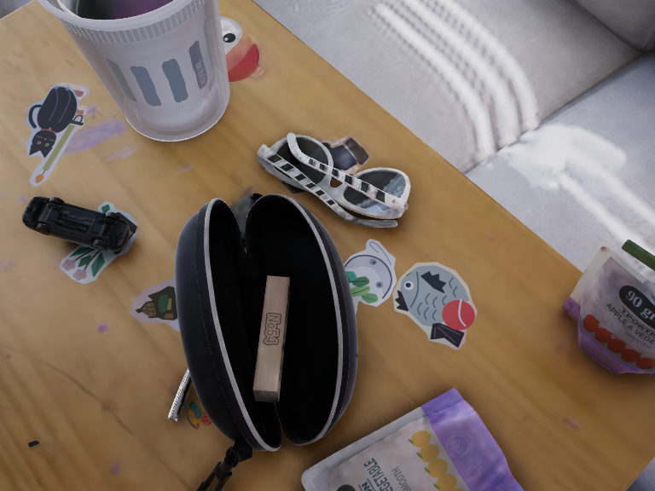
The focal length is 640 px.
Looking through the camera, the black toy car seen at (115, 236) is about 0.454 m away.
The range from the camera to the white sunglasses seen at (384, 186) is 0.465 m.
The distance between the lens and the pouch seen at (610, 337) is 0.383 m.
Comparing how far the black container seen at (323, 319) and pixel (94, 193) are from the camera, the nearer is the black container seen at (323, 319).
